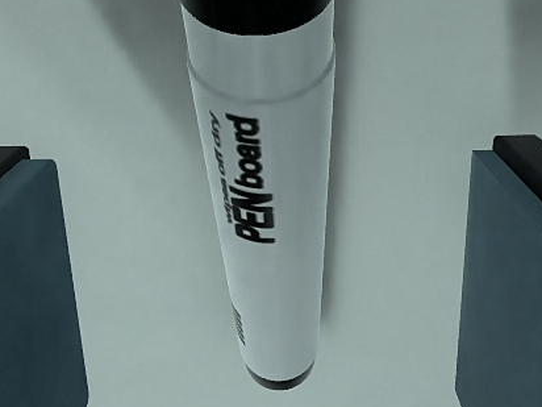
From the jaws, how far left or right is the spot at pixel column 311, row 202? 5 mm right.
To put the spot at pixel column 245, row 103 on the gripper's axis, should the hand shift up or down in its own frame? Up.
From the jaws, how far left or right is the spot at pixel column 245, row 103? 2 mm left.
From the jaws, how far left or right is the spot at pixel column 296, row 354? 4 mm right.
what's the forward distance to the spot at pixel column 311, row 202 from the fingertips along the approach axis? 19 mm.
